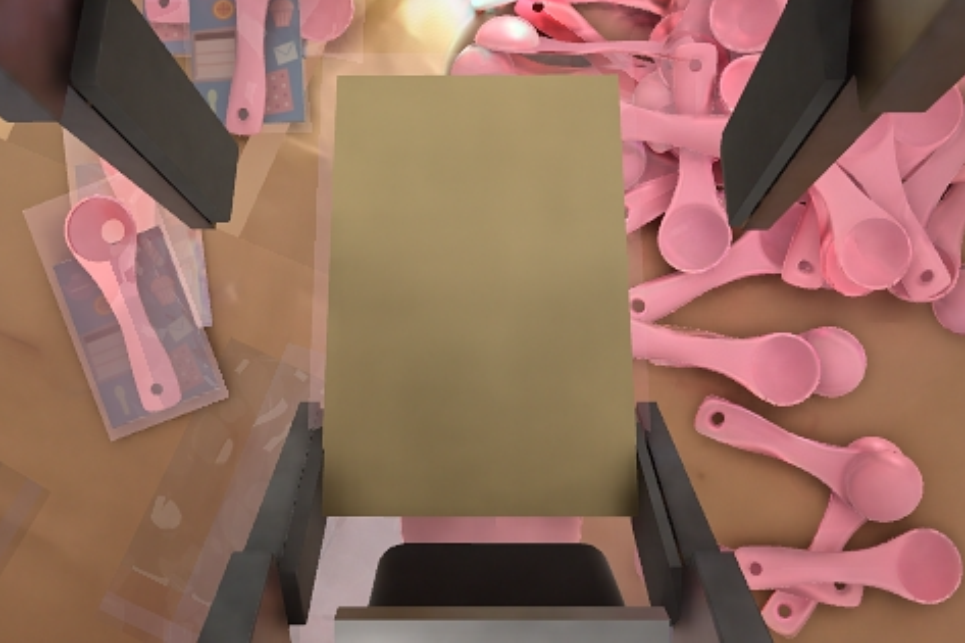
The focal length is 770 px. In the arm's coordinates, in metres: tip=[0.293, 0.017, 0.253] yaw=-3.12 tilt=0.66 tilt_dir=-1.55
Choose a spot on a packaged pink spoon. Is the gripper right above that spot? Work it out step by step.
Packaged pink spoon: pixel (186, 243)
Where the gripper would land: (467, 406)
Offset right in the picture ≈ -0.149 m
Offset up in the picture ≈ 0.086 m
Picture right, in the arm's axes = (cos(yaw), sin(yaw)) = (cos(-3.12), sin(-3.12)) = (-1.000, -0.022)
Picture up, in the arm's axes = (-sin(yaw), cos(yaw)) = (0.022, -1.000)
Move = offset right × picture right + offset up × picture up = -0.149 × (-1.000, -0.022) + 0.086 × (0.022, -1.000) = (0.151, -0.083) m
Goal = tip + move = (0.293, 0.017) + (0.151, -0.083) = (0.444, -0.066) m
Distance to move = √(0.151² + (-0.083)²) = 0.172 m
Lined up (within 0.02 m)? 0.172 ≥ 0.02, so no
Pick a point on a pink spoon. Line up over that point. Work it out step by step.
Pink spoon: pixel (904, 558)
Where the gripper would land: (467, 406)
Offset right in the picture ≈ 0.227 m
Offset up in the picture ≈ -0.078 m
Picture right, in the arm's axes = (cos(yaw), sin(yaw)) = (cos(-3.12), sin(-3.12)) = (-1.000, -0.022)
Picture up, in the arm's axes = (-sin(yaw), cos(yaw)) = (0.022, -1.000)
Move = offset right × picture right + offset up × picture up = 0.227 × (-1.000, -0.022) + (-0.078) × (0.022, -1.000) = (-0.229, 0.073) m
Goal = tip + move = (0.293, 0.017) + (-0.229, 0.073) = (0.064, 0.090) m
Distance to move = √((-0.229)² + 0.073²) = 0.240 m
Lined up to begin with (within 0.02 m)? 0.240 ≥ 0.02, so no
